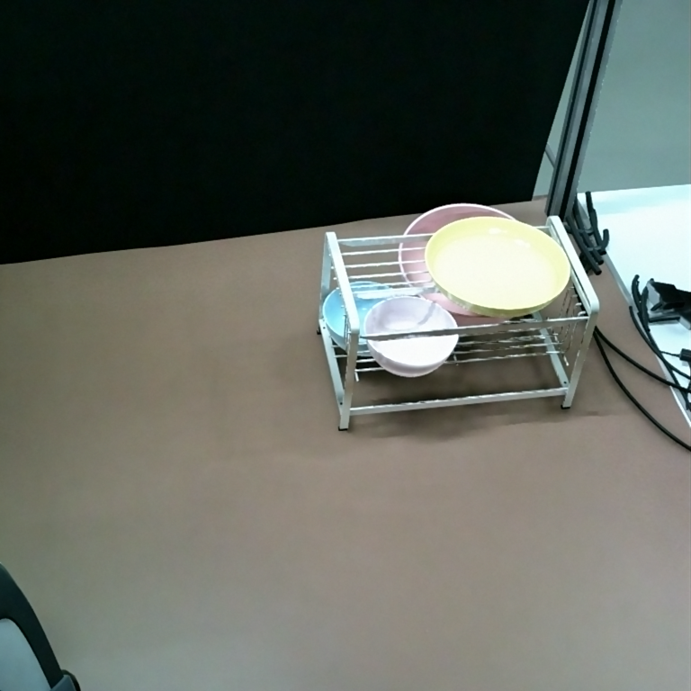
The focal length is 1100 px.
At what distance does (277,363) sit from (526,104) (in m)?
0.54

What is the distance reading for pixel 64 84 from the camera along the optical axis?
143.6 centimetres

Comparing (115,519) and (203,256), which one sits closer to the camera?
(115,519)

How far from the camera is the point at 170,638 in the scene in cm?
121.4

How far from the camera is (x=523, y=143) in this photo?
1705 mm

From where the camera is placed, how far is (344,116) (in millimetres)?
1592

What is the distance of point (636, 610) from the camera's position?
1.27 m

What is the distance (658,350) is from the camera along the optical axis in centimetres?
157.0

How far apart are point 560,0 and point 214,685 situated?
1009mm

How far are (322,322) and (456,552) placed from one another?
1.279 ft

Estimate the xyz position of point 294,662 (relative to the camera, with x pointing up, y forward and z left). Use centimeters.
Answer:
(-34.5, 120.3, 5.5)

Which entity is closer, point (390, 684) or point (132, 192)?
point (390, 684)

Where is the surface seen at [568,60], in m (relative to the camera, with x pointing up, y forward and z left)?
(0.414, 1.607, -0.324)

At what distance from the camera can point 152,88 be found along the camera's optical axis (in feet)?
4.88

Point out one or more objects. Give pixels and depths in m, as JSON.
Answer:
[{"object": "white dish rack", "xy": [341, 397], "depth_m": 1.438}, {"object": "yellow plate", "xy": [509, 284], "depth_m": 1.396}]

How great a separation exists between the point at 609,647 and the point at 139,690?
51.9 cm

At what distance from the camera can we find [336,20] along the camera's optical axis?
4.850ft

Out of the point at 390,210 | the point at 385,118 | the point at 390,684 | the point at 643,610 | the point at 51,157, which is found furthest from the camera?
the point at 390,210
